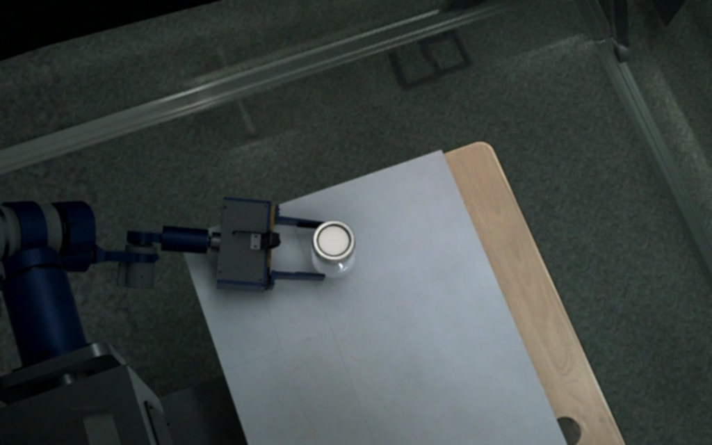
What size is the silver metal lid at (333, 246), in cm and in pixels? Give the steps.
Physical span ≈ 7.4 cm
Endpoints: (333, 220), (333, 264)
Span in the image = 264 − 220 = 44 px
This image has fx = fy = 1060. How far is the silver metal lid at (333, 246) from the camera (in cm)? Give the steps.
Distance from the camera = focal length × physical span / span in the image = 1060 × 7.4 / 44 = 178.3 cm
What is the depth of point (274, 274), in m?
1.800
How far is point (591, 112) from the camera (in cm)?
264.2
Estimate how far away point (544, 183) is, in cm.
257.8
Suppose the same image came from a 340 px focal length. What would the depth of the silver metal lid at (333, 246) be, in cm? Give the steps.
Distance from the camera = focal length × physical span / span in the image = 340 × 7.4 / 44 = 57.2 cm
